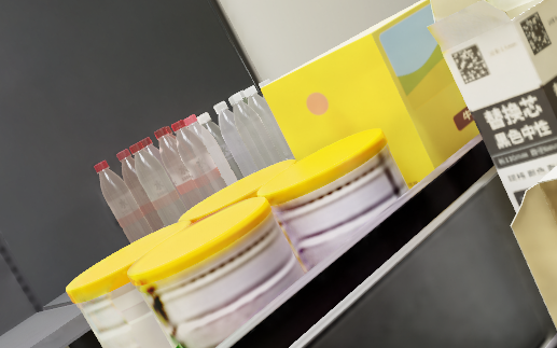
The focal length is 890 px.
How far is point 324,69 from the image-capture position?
2.140 feet

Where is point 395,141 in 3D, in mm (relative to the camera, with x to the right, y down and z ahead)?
(84, -23, 633)

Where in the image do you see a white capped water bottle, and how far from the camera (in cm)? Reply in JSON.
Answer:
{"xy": [256, 133], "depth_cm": 210.6}

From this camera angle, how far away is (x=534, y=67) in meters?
0.42

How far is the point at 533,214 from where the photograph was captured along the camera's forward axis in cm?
27.1

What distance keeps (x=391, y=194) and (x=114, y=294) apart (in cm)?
20.1

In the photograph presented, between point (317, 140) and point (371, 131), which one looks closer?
point (371, 131)

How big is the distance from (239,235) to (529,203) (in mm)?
280

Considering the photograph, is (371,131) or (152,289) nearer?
(152,289)

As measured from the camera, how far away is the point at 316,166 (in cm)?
60.2

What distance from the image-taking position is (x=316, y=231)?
581 millimetres

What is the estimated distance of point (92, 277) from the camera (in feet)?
2.08

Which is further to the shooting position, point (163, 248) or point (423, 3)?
point (423, 3)

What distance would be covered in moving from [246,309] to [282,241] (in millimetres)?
55

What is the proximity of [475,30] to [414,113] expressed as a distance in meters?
0.18

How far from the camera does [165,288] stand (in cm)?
53.5

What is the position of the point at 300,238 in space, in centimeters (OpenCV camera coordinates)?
(1.4, 4.3, 59.2)

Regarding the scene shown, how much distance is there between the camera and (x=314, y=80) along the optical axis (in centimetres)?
66.6
